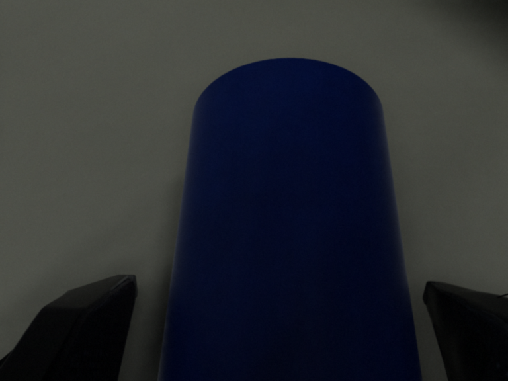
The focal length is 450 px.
Is pixel (47, 15) located at the right of the gripper, in this picture? Reply YES or NO.
Answer:
NO
Looking at the image, does pixel (465, 243) sit to the right of the end effector? Reply YES or NO.
Answer:
YES
What distance along the pointing axis separates the jaws from pixel (465, 243) in inches? No need to be exact.
Answer:
Roughly 1 in
Given the gripper's current pointing direction, how far ahead of the fingertips is pixel (47, 15) in inches? No need to be exact.
Answer:
Roughly 4 in
How far from the camera would you say pixel (141, 267) is in inches? No need to be exact.
Answer:
Roughly 5 in
